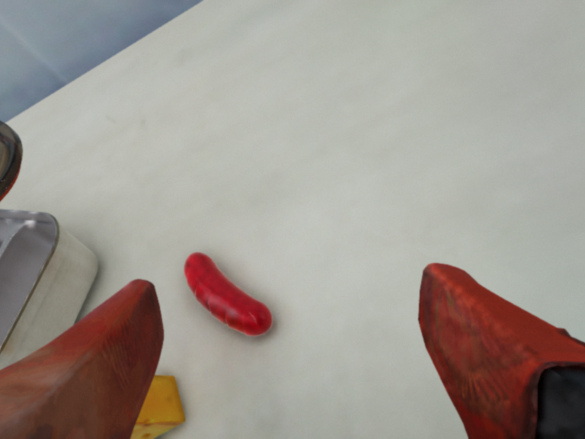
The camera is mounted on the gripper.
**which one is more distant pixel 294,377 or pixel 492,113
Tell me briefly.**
Looking at pixel 294,377 and pixel 492,113, the one further back is pixel 492,113.

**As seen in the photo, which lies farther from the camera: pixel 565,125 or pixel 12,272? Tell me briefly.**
Given pixel 565,125 and pixel 12,272, the farther one from the lens is pixel 12,272.

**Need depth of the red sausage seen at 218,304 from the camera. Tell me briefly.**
Along the camera's viewing axis, the red sausage seen at 218,304 is 29.5 cm out.

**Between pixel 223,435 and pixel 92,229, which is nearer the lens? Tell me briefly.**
Checking pixel 92,229 against pixel 223,435, the one with less depth is pixel 223,435.

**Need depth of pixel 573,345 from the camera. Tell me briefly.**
Pixel 573,345 appears at a camera distance of 7.4 cm.

